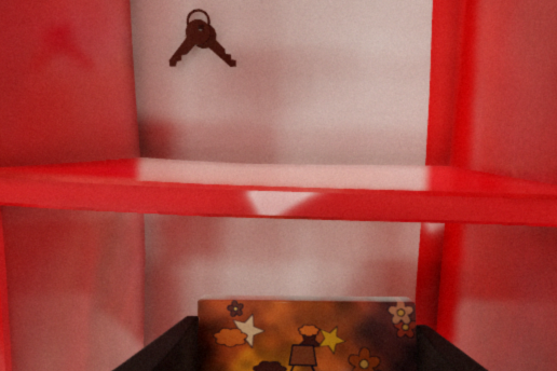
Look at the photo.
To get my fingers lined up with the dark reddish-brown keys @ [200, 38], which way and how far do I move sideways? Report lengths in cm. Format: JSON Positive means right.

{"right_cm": -4.0}

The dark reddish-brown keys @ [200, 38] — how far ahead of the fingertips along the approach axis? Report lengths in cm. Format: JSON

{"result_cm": 8.3}

